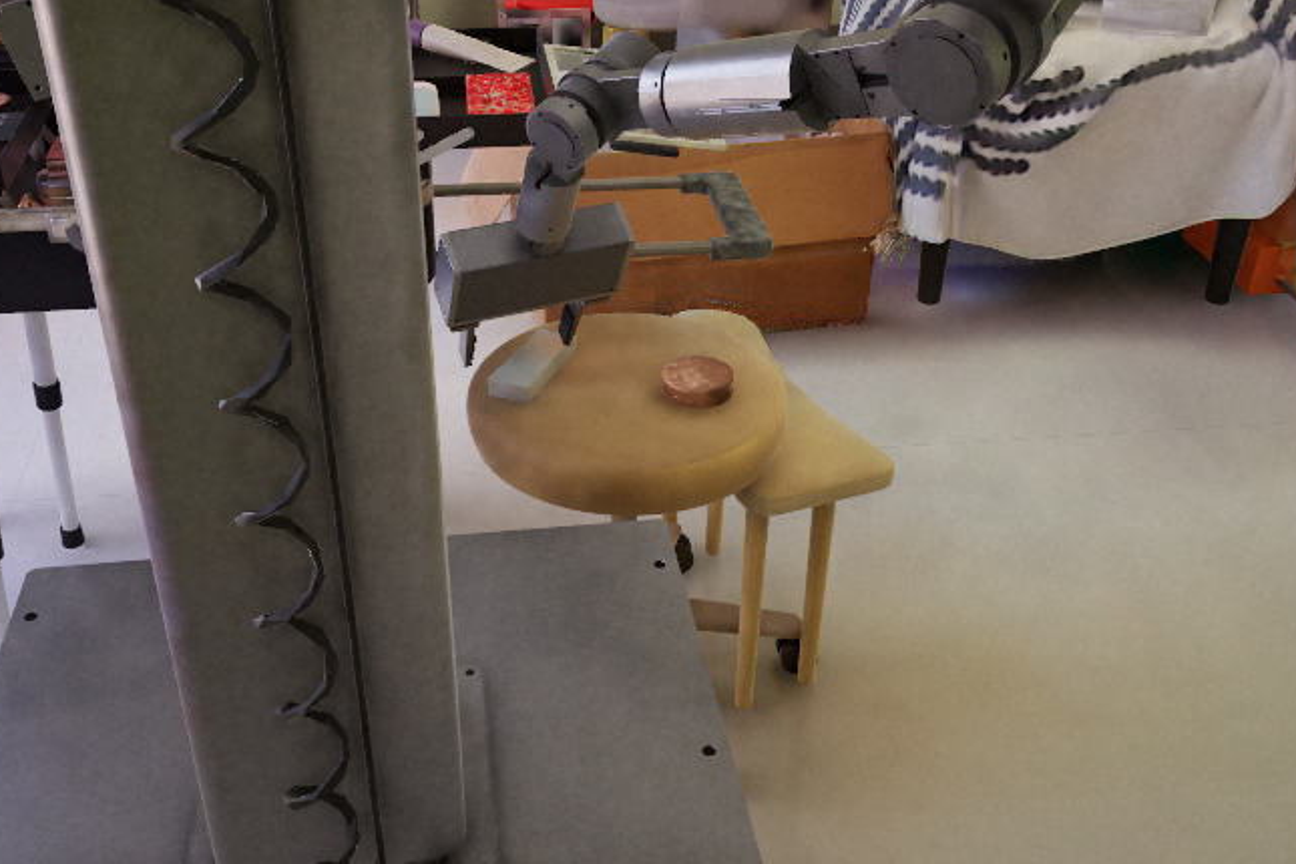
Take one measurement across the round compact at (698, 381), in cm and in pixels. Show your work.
Physical span ~ 7.0 cm
Endpoints: (661, 381), (732, 381)
Apparent span = 732 - 661 = 71 px
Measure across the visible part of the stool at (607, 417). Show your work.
Physical span ~ 31.4 cm
Endpoints: (466, 417), (787, 417)
Apparent span = 787 - 466 = 321 px
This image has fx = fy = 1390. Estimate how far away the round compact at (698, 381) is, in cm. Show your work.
Depth = focal length * physical span / apparent span = 1390 * 7.0 / 71 = 137.0 cm
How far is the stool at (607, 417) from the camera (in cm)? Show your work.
Depth = focal length * physical span / apparent span = 1390 * 31.4 / 321 = 136.0 cm
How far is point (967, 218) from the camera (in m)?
2.194
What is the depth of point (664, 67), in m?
1.010
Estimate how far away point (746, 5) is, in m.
2.376
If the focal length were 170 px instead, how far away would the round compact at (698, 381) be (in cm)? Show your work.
Depth = focal length * physical span / apparent span = 170 * 7.0 / 71 = 16.8 cm
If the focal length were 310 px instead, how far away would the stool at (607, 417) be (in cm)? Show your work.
Depth = focal length * physical span / apparent span = 310 * 31.4 / 321 = 30.3 cm
